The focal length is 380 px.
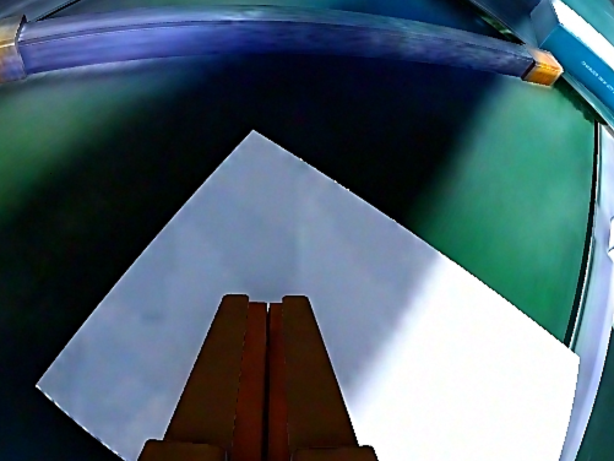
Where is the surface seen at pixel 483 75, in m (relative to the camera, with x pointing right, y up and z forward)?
(0.153, 0.129, 0.286)

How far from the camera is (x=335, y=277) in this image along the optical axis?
117 mm

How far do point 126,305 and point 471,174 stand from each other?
0.671 ft

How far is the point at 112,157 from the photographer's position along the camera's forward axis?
0.524 ft

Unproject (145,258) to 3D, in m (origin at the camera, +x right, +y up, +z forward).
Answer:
(-0.046, -0.008, 0.103)

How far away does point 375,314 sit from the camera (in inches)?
4.54

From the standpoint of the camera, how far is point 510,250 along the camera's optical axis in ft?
0.67

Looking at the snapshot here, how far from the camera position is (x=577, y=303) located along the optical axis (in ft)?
0.66

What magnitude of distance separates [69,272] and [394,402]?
12.9 centimetres

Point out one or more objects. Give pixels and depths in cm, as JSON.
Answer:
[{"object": "bar", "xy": [161, 28], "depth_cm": 17.7}]

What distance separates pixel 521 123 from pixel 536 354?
214 mm

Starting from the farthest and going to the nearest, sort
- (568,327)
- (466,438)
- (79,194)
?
(568,327) > (79,194) > (466,438)

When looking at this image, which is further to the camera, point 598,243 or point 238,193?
point 598,243

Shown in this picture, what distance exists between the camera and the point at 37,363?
0.373ft

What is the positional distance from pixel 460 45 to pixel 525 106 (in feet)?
0.28

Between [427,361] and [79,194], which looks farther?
[79,194]

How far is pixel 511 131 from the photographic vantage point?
260 mm

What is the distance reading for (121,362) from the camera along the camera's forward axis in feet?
0.29
